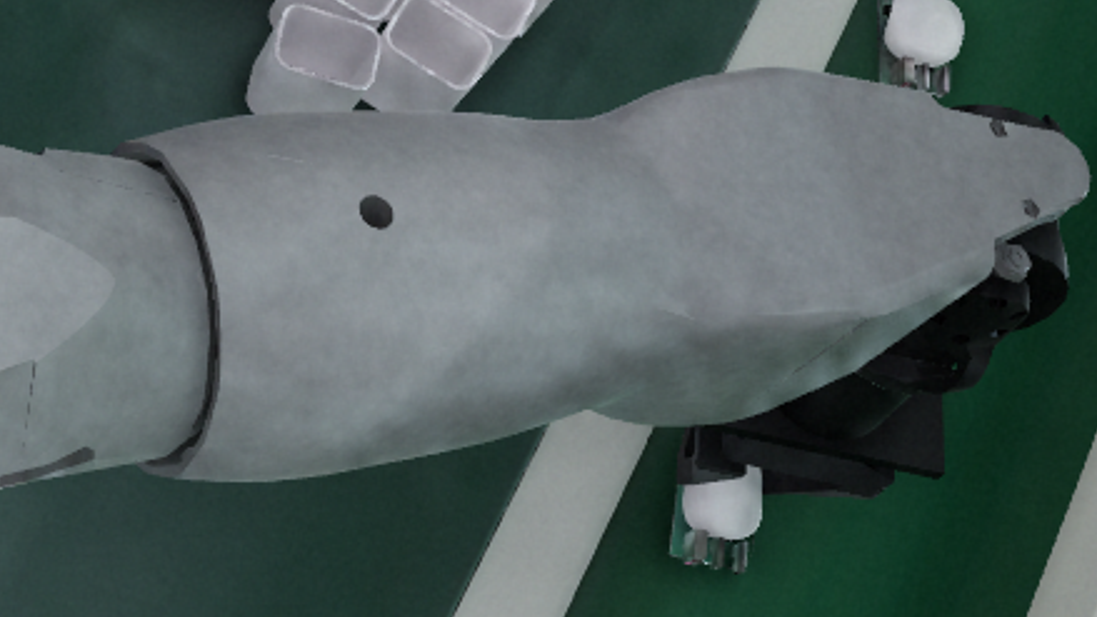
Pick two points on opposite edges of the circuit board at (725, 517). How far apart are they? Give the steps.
Actual span: about 3.6 cm
Opposite edges: (675, 512), (759, 521)
Span in the image = sqrt((759 - 675)^2 + (521 - 512)^2) = 84 px
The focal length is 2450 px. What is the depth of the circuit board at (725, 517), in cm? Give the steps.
Distance from the camera = focal length * actual span / span in the image = 2450 * 3.6 / 84 = 105.0 cm
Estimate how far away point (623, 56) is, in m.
1.10
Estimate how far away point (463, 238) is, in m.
0.68
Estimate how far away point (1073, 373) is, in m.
1.14
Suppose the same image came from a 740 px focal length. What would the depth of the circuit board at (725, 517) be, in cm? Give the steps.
Distance from the camera = focal length * actual span / span in the image = 740 * 3.6 / 84 = 31.7 cm
